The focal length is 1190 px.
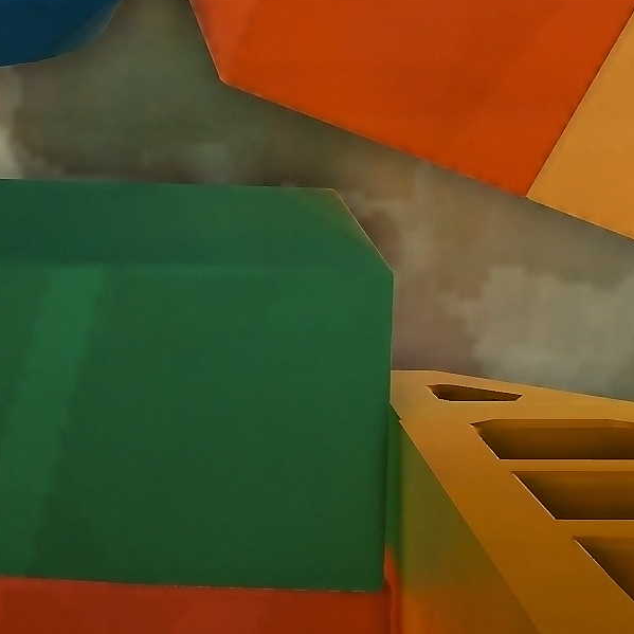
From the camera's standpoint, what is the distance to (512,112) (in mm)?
67

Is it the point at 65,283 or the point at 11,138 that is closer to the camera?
the point at 65,283

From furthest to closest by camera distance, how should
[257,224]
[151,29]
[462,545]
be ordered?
[151,29]
[257,224]
[462,545]

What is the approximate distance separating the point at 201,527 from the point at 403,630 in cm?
1.3

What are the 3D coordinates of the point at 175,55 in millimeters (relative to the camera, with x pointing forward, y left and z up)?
(98, 12, 22)

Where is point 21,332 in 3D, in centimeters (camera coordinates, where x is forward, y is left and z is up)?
(7.0, 1.8, -0.1)

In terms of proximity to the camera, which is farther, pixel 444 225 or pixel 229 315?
pixel 444 225

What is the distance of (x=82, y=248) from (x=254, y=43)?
0.054 feet

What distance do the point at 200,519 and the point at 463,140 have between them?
2.7 centimetres

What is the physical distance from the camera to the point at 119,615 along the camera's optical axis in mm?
72

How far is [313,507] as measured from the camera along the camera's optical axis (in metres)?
0.072

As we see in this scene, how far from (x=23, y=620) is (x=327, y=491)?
2.0cm

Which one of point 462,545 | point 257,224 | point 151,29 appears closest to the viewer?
point 462,545

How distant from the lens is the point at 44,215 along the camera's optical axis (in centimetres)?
7.2

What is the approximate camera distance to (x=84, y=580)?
0.236ft

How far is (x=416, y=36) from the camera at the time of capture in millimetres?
64

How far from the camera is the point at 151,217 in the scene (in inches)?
2.82

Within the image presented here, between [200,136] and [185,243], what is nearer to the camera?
[185,243]

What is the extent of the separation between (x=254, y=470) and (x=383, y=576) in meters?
0.010

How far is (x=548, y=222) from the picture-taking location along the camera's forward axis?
0.107 metres

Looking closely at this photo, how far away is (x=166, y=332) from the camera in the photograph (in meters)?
0.070

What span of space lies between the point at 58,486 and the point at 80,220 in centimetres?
1.6

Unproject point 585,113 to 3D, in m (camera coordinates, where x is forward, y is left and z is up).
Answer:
(0.067, -0.015, 0.011)
